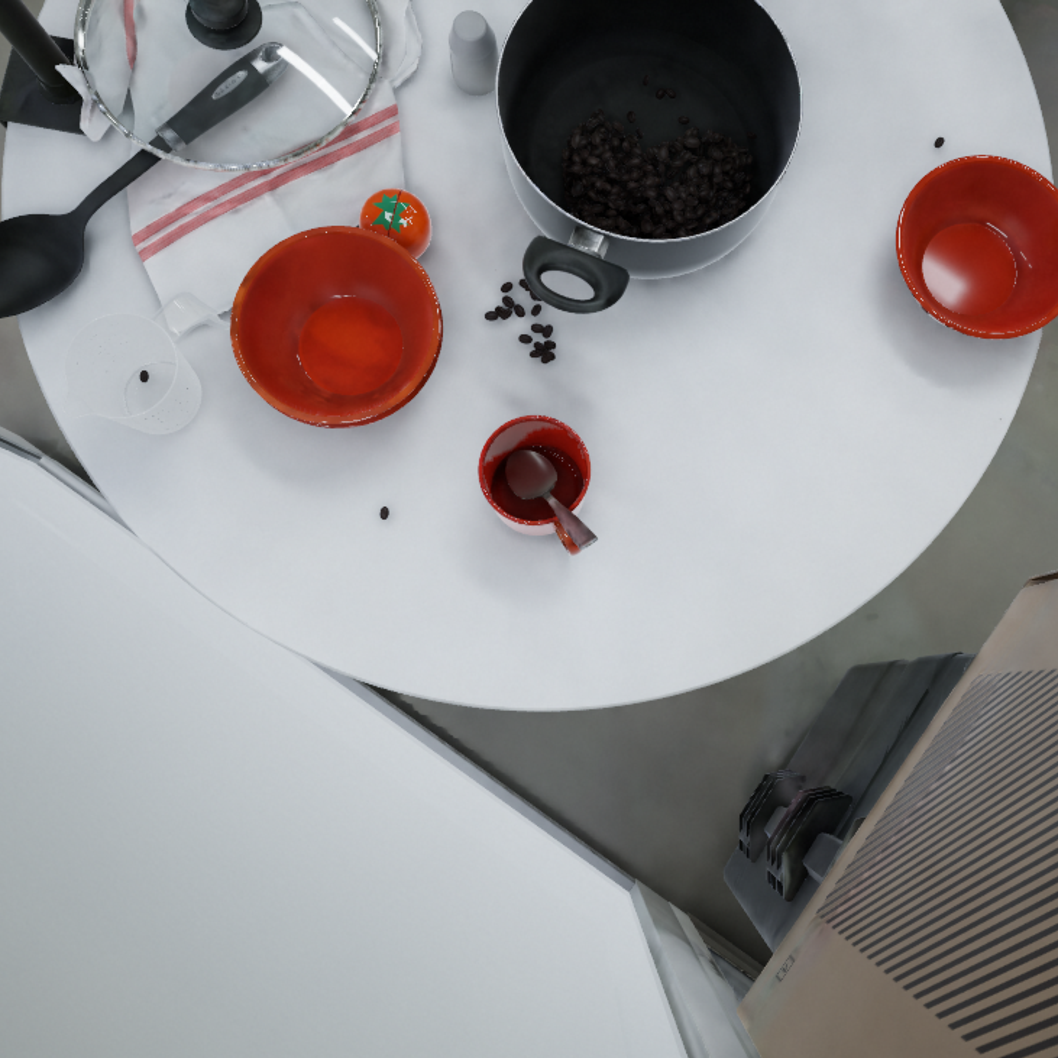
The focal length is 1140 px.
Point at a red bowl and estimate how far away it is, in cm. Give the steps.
Position in the image: (346, 332)
Edge pixels: (230, 324), (441, 324)
Apparent size = 441 - 230 = 211 px
Real size ≈ 16.3 cm
Depth = focal length * real size / apparent size = 1140 * 16.3 / 211 = 88.1 cm
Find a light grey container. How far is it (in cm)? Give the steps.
Position in the image: (463, 41)
Edge pixels: (474, 11), (474, 95)
Apparent size = 95 - 11 = 84 px
Real size ≈ 7.5 cm
Depth = focal length * real size / apparent size = 1140 * 7.5 / 84 = 101.8 cm
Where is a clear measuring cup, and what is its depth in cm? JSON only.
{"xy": [109, 364], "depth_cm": 90.6}
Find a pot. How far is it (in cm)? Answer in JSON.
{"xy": [669, 42], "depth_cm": 100.7}
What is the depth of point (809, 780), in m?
1.40
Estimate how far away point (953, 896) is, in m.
0.54
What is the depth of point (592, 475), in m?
0.96
